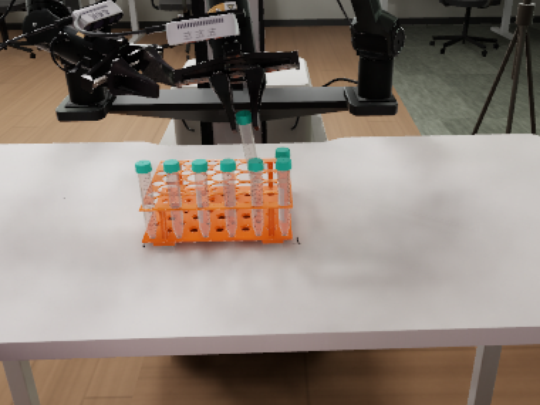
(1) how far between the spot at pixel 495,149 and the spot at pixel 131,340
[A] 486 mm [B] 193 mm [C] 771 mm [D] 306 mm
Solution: [C]
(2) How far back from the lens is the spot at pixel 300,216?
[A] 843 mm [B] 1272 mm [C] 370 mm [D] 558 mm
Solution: [A]
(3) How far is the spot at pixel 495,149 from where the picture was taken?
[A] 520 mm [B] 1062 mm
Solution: [B]
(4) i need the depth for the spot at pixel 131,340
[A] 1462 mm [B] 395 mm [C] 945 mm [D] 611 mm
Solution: [D]
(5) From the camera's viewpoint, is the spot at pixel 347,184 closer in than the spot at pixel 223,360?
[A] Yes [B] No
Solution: [A]
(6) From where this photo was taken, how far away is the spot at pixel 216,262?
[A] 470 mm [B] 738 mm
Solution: [B]
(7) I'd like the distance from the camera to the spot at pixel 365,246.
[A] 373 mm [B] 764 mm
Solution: [B]
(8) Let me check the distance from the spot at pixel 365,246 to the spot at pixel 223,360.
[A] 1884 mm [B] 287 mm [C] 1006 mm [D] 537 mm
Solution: [C]
